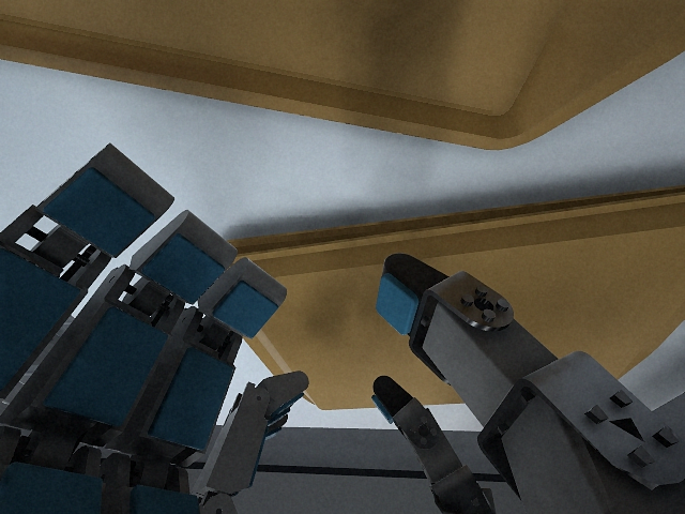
The z-distance from the camera to pixel (x=455, y=120) is 0.19m.
Measured in 3D, the distance from pixel (x=455, y=120) to pixel (x=621, y=70) is 0.08m.
Comparing how far pixel (x=391, y=280) and pixel (x=196, y=60) are from the camera, the nearer is pixel (x=391, y=280).
A string stretched from pixel (x=379, y=327) to pixel (x=335, y=295) would measure 0.06m.
Behind pixel (x=621, y=70), at a greater camera distance, sits pixel (x=379, y=327), by 0.14m.
